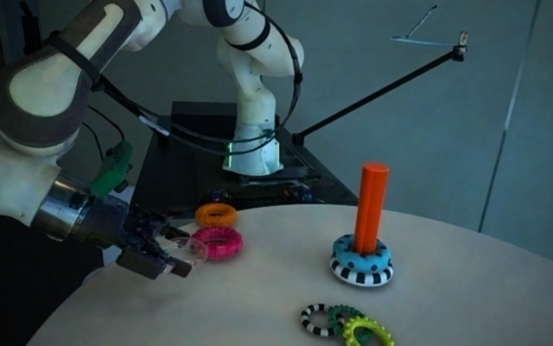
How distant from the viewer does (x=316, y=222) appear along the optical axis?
2.756ft

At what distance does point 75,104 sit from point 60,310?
29.1cm

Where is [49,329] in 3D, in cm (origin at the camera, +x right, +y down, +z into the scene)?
(-29.6, 20.3, 50.1)

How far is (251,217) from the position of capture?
0.845 metres

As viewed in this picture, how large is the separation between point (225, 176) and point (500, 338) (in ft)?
2.709

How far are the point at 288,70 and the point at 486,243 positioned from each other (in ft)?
2.017

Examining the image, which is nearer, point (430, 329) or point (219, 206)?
point (430, 329)

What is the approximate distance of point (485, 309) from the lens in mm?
593

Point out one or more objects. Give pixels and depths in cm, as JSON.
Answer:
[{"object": "pink ring", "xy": [231, 249], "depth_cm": 67.7}, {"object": "yellow green ring", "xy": [348, 324], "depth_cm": 50.3}, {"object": "orange upright post", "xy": [368, 192], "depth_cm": 60.2}, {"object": "orange ring", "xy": [200, 212], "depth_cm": 80.3}, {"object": "clear transparent ring", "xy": [175, 242], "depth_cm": 62.7}, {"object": "dark green ring", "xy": [341, 307], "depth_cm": 54.9}]

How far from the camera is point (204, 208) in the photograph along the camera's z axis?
824 mm

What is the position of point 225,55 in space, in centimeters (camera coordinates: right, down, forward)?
(-14.0, -32.0, 105.1)

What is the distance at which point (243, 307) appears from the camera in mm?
564

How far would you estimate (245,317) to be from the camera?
54.3 centimetres

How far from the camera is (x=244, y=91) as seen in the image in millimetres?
1054

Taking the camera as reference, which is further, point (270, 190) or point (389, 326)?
point (270, 190)

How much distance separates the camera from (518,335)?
1.779 ft

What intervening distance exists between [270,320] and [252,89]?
2.236ft
